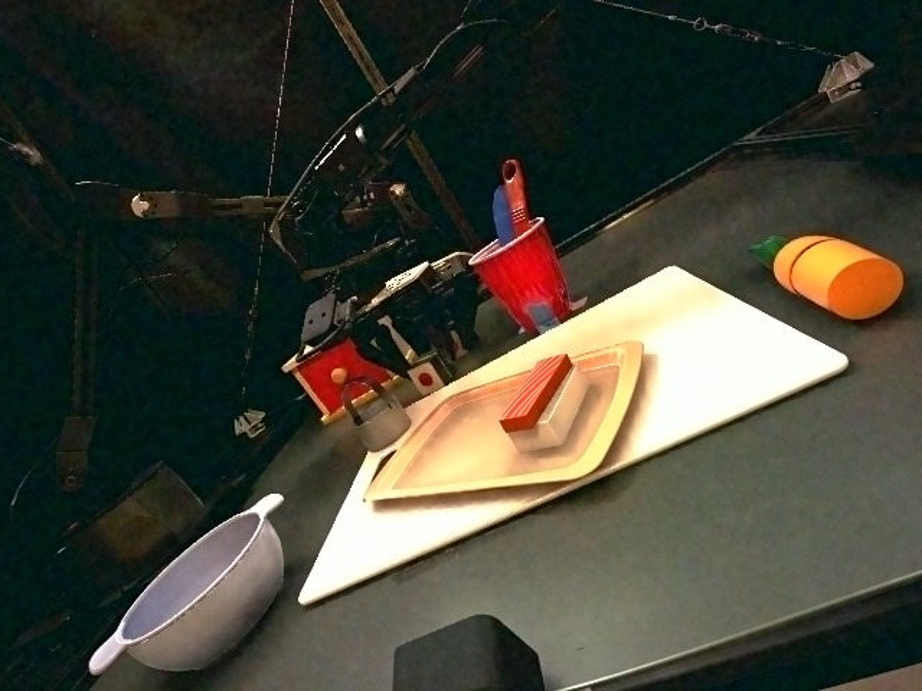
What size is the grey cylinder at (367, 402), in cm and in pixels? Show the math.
True span ≈ 7.7 cm
Opposite edges: (351, 380), (394, 441)
Apparent span = √((394 - 351)² + (441 - 380)²) = 75 px
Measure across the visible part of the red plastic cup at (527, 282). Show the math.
True span ≈ 7.8 cm
Opposite edges: (498, 299), (558, 265)
Apparent span = √((558 - 498)² + (299 - 265)²) = 69 px
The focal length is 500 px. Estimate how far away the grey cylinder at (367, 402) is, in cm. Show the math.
Depth = focal length · true span / apparent span = 500 · 7.7 / 75 = 51.3 cm
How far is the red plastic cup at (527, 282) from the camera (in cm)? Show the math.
Depth = focal length · true span / apparent span = 500 · 7.8 / 69 = 56.5 cm
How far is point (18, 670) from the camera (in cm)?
52.9
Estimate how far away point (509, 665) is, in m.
0.171
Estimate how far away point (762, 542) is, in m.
0.198
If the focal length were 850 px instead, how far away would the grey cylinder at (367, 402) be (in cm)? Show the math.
Depth = focal length · true span / apparent span = 850 · 7.7 / 75 = 87.3 cm
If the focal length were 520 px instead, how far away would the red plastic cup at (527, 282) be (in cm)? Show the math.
Depth = focal length · true span / apparent span = 520 · 7.8 / 69 = 58.8 cm
